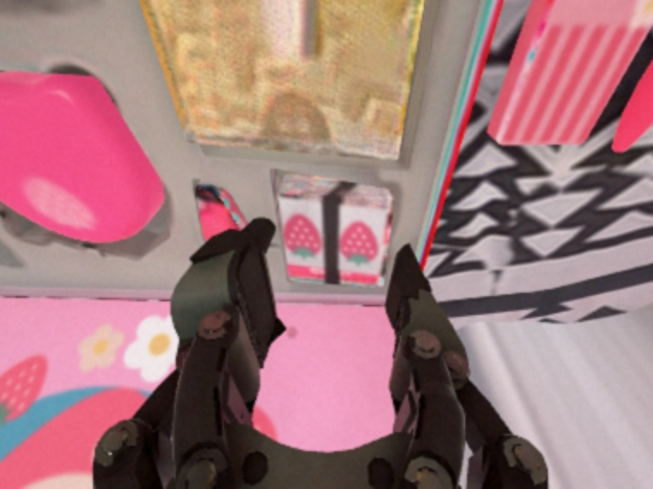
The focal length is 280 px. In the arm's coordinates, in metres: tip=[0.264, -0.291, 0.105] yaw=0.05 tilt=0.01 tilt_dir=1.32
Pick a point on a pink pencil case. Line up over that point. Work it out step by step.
Pink pencil case: at (550, 105)
Going straight down, the gripper lands at: (335, 243)
Error right in the picture ≈ 0.100 m
Error up in the picture ≈ 0.051 m
Picture right, in the arm's axes = (cos(yaw), sin(yaw)) = (cos(0.05), sin(0.05)) = (0.999, 0.050)
Picture up, in the arm's axes = (-sin(yaw), cos(yaw)) = (-0.050, 0.999)
Move = error right × picture right + error up × picture up = 0.100 × (0.999, 0.050) + 0.051 × (-0.050, 0.999) = (0.097, 0.056) m
Goal = tip + move = (0.264, -0.291) + (0.097, 0.056) = (0.361, -0.235) m
Distance to move = √(0.097² + 0.056²) = 0.112 m
Lined up to begin with (within 0.02 m)? 0.112 ≥ 0.02, so no
